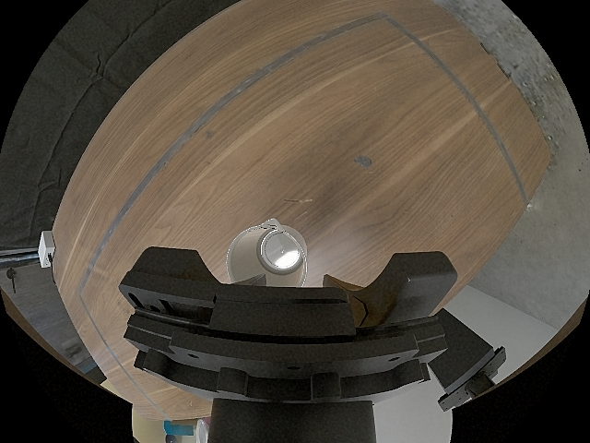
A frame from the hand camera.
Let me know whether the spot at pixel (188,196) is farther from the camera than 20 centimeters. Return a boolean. true
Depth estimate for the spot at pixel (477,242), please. About 24.8 centimeters from the camera.
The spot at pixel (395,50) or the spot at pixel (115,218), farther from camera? The spot at pixel (115,218), I'd say.
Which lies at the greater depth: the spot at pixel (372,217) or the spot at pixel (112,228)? The spot at pixel (112,228) sits farther back.
